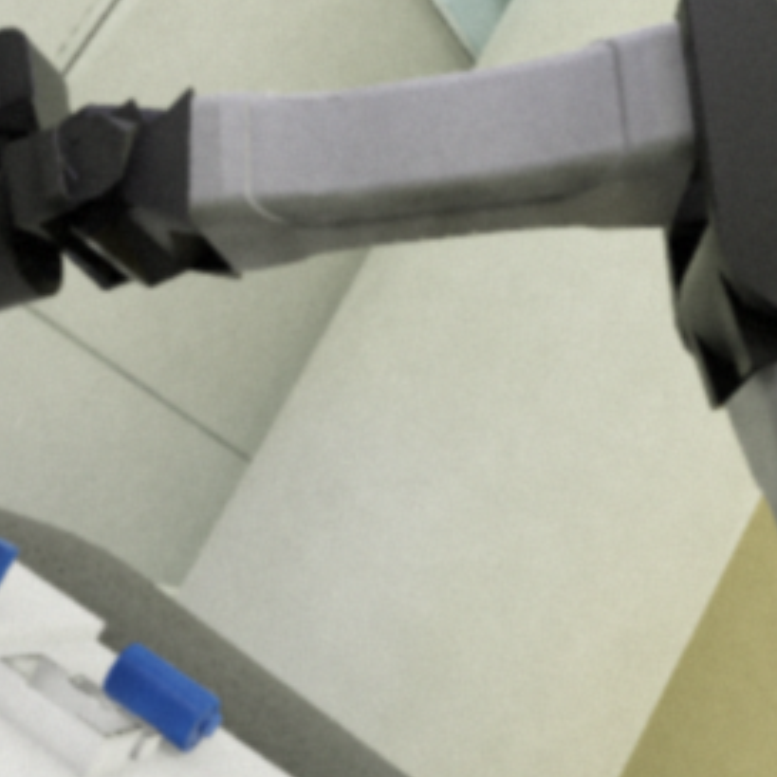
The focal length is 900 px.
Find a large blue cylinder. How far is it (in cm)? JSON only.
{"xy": [155, 698], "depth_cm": 48.1}
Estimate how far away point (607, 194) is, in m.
0.324
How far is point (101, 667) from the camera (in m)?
0.545
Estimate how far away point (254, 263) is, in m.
0.381
